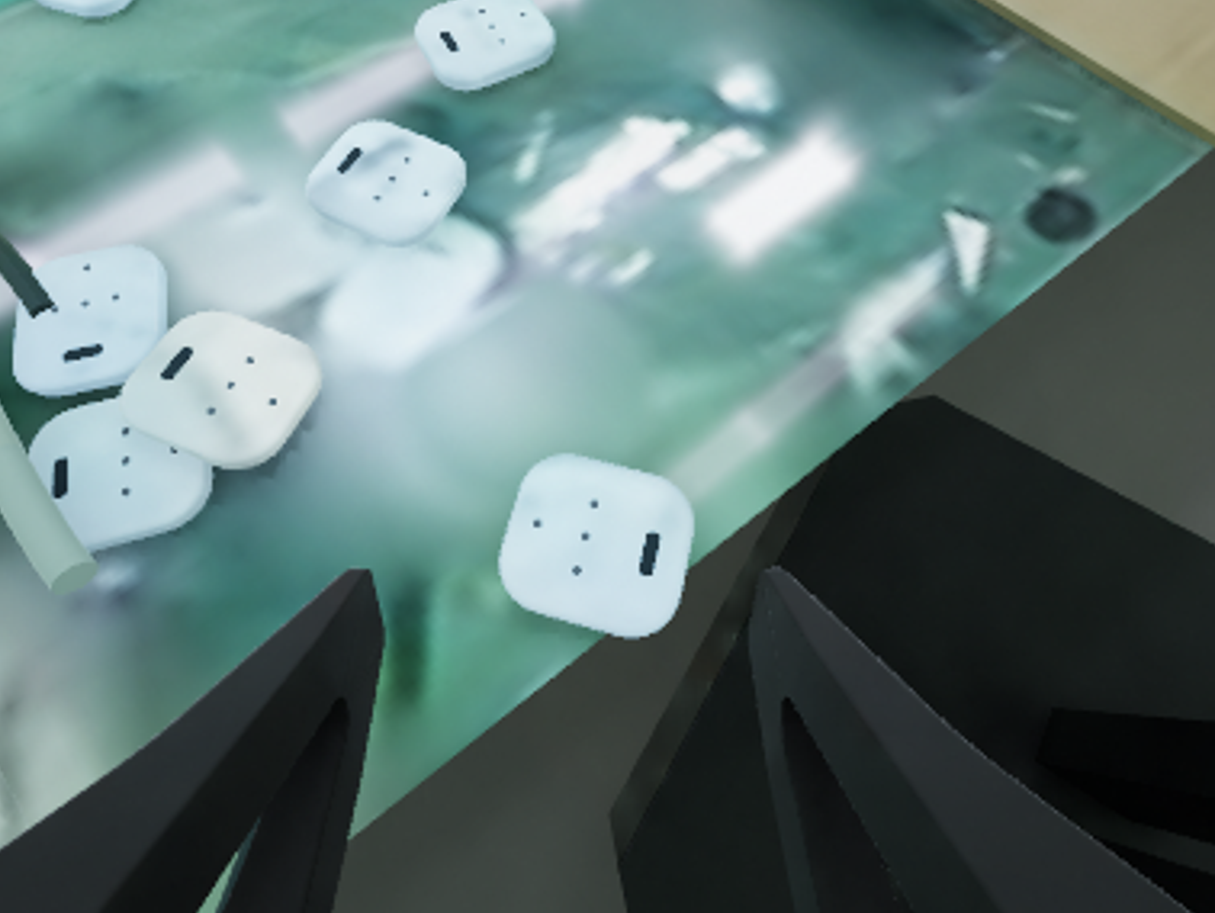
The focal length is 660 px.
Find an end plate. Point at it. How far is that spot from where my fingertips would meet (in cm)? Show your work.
Where the fingertips would meet: pixel (566, 604), depth ≈ 8.9 cm
End plate: pixel (638, 535), depth ≈ 13.2 cm
Ahead = object depth − fingertip depth = 13.2 − 8.9 = 4.3 cm
Right of the fingertips ≈ 1.4 cm
Down from the fingertips ≈ 0.1 cm
Total distance = √(ahead² + right² + down²) = √(4.3² + 1.4² + 0.1²) = 4.5 cm
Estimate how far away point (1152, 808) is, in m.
0.496
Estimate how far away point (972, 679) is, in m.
0.599
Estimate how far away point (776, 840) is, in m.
0.552
